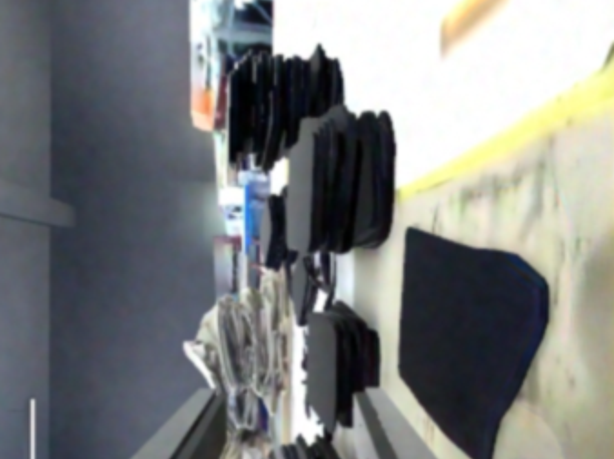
Query: How far apart are the fingertips and the spot at (x=611, y=222) in cm? Format: JSON
Result: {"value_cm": 16.5}
Query: From the tips of the fingers, how far forward along the approach axis is the black offcut in cm? Format: JSON
Result: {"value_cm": 19.7}
Query: To get my fingers lined up with the black offcut, which way and how far do I move sideways in cm? Format: JSON Count right as positive.
Result: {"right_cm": 10.5}
Query: How far is the spot at (x=382, y=371) from my fingertips in cm? Format: JSON
Result: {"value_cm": 33.2}
